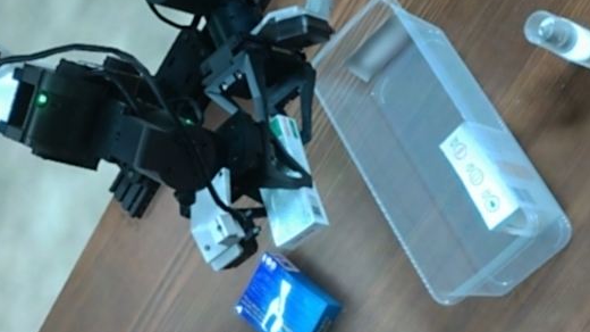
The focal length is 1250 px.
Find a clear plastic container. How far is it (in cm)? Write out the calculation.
Location: (401, 84)
Endpoints: (346, 25), (517, 284)
Size in the image = √((517 − 346)² + (284 − 25)²) = 310 px
Real size ≈ 32.3 cm
Depth = focal length × real size / size in the image = 1250 × 32.3 / 310 = 130.2 cm
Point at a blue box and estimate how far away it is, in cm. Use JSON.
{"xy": [301, 328], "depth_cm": 139.7}
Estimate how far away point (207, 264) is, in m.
1.550
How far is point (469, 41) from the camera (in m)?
1.337
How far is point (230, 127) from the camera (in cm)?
115.0
